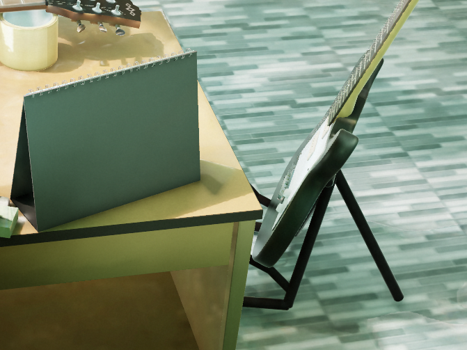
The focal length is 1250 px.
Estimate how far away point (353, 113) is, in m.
2.32
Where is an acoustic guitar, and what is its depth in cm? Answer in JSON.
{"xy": [104, 14], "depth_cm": 196.7}
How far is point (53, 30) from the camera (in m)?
1.94
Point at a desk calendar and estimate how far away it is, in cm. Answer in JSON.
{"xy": [131, 109], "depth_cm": 164.6}
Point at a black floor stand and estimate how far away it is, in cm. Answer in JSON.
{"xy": [304, 253], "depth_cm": 242.3}
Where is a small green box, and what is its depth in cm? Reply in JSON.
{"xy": [8, 217], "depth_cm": 162.5}
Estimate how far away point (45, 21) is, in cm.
198.6
